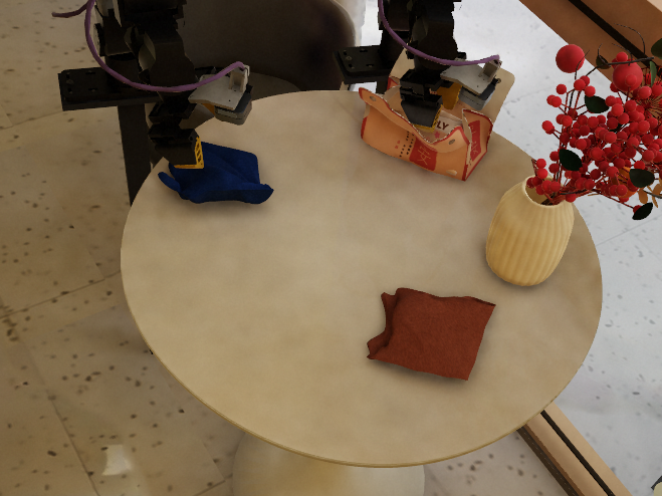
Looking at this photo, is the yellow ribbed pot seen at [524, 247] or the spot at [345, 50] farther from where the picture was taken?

The farther one is the spot at [345, 50].

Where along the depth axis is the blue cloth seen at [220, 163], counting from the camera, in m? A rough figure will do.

It's roughly 1.3 metres from the lens.

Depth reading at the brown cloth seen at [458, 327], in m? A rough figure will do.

Depth: 1.2 metres.

